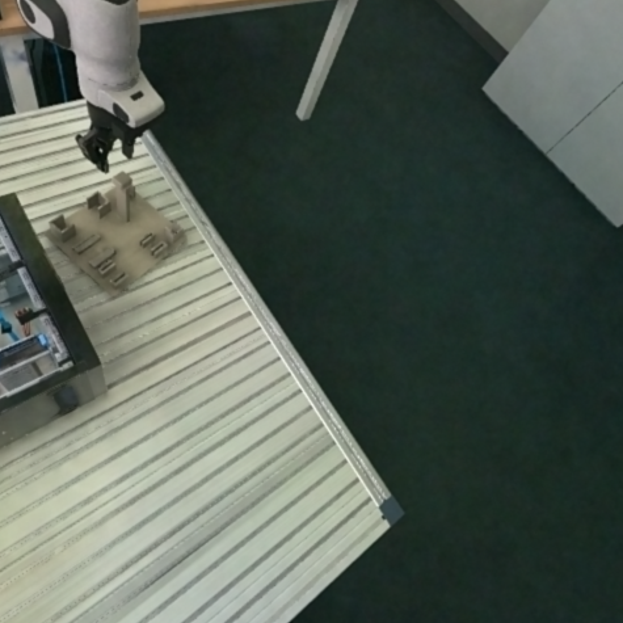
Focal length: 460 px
Measure the width of the grey brown parts holder from the image. In m, please.
Around 0.215 m, I'd say.

Where along the depth axis is the grey brown parts holder, counting from the camera in m?
About 0.979 m from the camera.

